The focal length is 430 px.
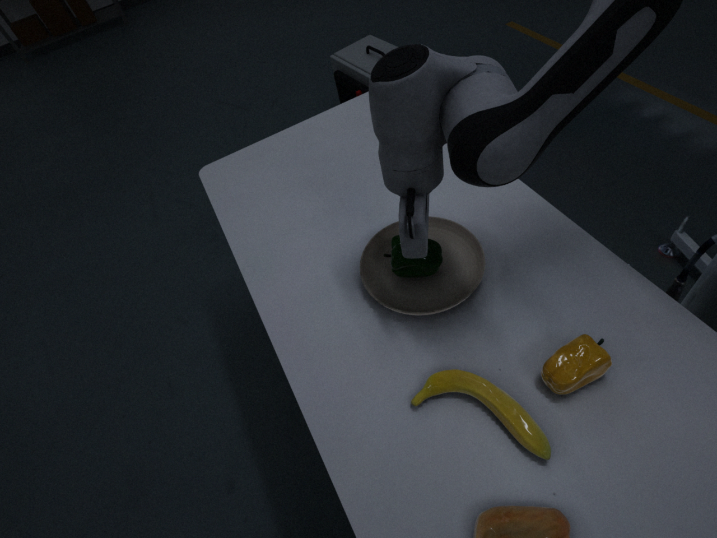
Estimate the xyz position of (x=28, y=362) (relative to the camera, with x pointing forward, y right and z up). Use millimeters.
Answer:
(1887, -1439, -410)

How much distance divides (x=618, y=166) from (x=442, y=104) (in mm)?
1811

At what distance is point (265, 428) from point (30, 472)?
0.887 meters

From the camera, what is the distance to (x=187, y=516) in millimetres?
1380

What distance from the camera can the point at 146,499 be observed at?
1.437m

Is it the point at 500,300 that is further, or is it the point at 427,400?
the point at 500,300

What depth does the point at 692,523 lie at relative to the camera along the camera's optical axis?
1.683ft

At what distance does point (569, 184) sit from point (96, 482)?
87.50 inches

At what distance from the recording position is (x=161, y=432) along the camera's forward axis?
1.573m

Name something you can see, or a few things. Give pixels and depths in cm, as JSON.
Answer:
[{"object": "yellow pepper", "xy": [582, 350], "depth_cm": 60.7}, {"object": "yellow banana", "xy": [515, 416], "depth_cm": 59.0}]

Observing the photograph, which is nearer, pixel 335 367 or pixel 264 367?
pixel 335 367

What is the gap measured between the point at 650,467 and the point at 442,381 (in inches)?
10.97

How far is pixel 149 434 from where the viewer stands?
1.578 meters

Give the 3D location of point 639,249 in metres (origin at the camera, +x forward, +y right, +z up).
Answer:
(1.676, 1.091, 0.077)

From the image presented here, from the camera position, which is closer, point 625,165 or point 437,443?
point 437,443

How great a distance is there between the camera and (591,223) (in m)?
1.794

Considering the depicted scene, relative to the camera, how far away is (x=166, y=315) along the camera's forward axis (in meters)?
1.910

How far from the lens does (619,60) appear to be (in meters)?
0.416
